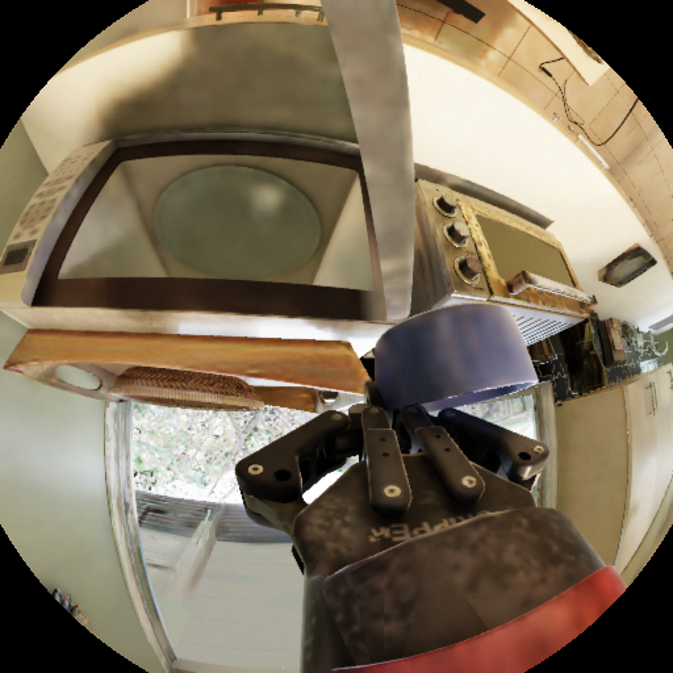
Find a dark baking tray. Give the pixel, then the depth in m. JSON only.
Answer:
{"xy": [625, 267], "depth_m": 0.571}

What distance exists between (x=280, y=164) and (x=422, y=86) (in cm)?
23.6

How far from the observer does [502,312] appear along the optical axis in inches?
4.94

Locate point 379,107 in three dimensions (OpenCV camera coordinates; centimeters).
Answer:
(1.4, -7.6, 6.4)

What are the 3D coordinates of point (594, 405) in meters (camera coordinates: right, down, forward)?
(0.969, 0.259, 0.633)

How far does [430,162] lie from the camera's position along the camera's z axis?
36.9cm

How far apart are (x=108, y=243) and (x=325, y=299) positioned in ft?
1.11

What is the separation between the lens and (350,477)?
0.265ft

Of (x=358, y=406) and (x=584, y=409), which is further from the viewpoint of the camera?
(x=584, y=409)

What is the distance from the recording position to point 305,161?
0.31 m

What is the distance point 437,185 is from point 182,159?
15.91 inches

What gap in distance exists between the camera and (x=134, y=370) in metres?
0.26

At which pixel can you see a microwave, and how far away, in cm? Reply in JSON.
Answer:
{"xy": [112, 226], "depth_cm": 27.0}

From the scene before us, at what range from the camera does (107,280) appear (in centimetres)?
18.9

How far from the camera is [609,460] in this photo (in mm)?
513

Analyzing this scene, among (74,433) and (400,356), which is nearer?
(400,356)

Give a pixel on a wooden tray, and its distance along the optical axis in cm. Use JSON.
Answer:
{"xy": [304, 366], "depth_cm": 25.8}

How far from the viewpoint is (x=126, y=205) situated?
0.969ft

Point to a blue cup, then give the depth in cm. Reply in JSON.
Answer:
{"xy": [480, 356], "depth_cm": 11.1}

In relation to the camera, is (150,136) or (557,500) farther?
(557,500)

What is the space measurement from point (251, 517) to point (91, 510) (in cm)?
73.8
